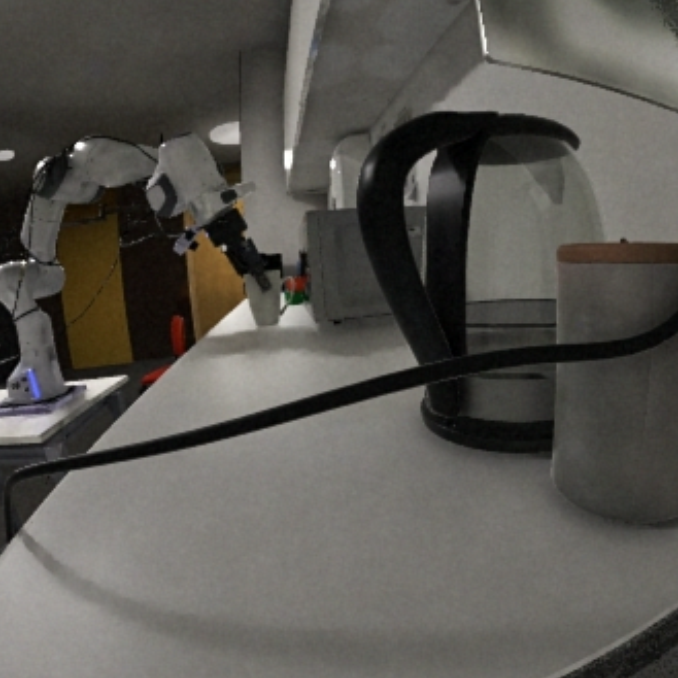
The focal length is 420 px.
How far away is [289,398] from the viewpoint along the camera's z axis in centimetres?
44.1

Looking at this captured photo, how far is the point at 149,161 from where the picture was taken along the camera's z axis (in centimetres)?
85.1

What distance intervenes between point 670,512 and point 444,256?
206 millimetres

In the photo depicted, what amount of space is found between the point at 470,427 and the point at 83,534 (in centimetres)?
26.2

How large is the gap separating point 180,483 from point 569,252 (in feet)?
0.904

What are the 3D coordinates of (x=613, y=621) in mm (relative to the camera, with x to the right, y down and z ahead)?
(97, 106, 108)

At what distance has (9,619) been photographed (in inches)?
4.99

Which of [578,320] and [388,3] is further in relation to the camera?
[388,3]

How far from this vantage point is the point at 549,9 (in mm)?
58

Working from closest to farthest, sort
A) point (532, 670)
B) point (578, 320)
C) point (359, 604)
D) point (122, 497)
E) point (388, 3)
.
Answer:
1. point (532, 670)
2. point (359, 604)
3. point (578, 320)
4. point (122, 497)
5. point (388, 3)

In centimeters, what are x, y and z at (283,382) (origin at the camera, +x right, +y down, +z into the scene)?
(-6.8, 5.2, 50.9)

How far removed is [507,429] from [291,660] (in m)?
0.198

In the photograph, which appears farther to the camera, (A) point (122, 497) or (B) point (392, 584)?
(A) point (122, 497)

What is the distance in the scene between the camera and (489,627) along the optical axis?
0.124 m

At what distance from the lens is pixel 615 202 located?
40.1 centimetres

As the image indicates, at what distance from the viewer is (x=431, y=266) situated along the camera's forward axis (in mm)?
282

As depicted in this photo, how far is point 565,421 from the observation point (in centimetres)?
19.0
